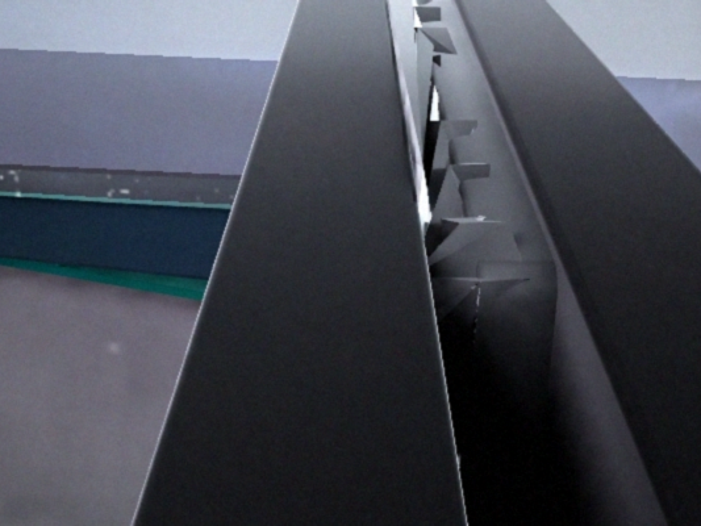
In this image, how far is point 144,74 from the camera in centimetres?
18.6

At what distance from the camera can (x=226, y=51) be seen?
183mm

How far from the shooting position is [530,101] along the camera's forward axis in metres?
0.053

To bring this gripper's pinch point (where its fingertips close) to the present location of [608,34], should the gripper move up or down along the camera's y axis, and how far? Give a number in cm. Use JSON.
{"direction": "up", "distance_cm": 3.3}

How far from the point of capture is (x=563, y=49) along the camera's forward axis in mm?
62

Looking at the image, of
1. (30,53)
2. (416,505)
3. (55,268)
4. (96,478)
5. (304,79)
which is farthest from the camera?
(96,478)

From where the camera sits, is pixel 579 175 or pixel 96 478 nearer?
pixel 579 175

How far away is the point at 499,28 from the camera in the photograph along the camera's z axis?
0.066m

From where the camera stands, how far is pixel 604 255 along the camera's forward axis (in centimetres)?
3.7

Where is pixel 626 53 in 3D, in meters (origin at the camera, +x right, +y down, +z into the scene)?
(0.050, -0.038, 0.184)

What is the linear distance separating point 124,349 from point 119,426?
7.8cm

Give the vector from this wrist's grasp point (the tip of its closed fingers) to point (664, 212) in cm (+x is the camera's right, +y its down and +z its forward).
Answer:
(0.7, 0.6, -4.4)

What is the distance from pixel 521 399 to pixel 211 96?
155 mm

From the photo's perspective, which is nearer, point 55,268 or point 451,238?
point 451,238

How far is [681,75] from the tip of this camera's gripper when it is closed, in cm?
11.7

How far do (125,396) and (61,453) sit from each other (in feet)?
0.285

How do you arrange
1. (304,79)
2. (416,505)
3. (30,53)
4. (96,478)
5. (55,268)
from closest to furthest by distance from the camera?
(416,505) < (304,79) < (30,53) < (55,268) < (96,478)

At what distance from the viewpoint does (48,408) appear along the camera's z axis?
99.5cm

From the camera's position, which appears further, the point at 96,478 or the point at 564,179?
the point at 96,478

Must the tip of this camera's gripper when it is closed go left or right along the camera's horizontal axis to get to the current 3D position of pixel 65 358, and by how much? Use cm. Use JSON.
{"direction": "left", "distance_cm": 28.6}

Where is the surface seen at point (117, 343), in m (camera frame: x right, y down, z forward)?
(-0.228, 0.079, 0.990)

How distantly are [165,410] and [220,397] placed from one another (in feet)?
3.262

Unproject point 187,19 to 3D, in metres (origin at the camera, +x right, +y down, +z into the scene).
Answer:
(-0.029, -0.044, 0.182)

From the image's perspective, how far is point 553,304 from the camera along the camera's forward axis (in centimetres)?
3.9

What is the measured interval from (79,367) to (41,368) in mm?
38

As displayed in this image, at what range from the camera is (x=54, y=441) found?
0.998m

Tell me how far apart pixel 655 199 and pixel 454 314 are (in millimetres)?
10
